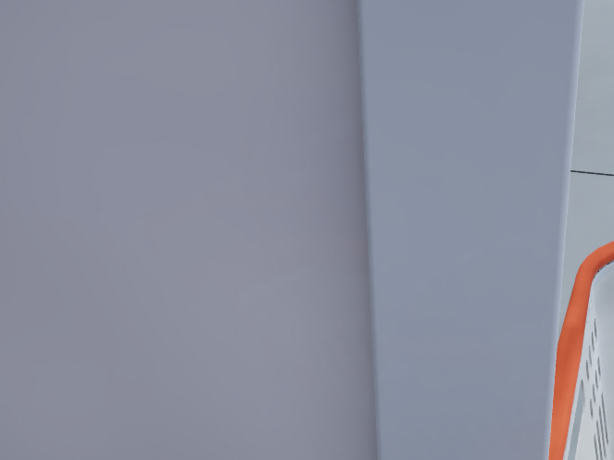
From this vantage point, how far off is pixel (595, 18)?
about 1.59 m
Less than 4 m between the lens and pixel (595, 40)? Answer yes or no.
yes
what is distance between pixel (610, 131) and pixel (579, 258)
about 0.27 m
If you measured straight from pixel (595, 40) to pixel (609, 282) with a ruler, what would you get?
about 0.88 m
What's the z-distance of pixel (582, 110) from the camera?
about 1.37 m
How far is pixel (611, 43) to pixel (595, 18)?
about 0.09 m
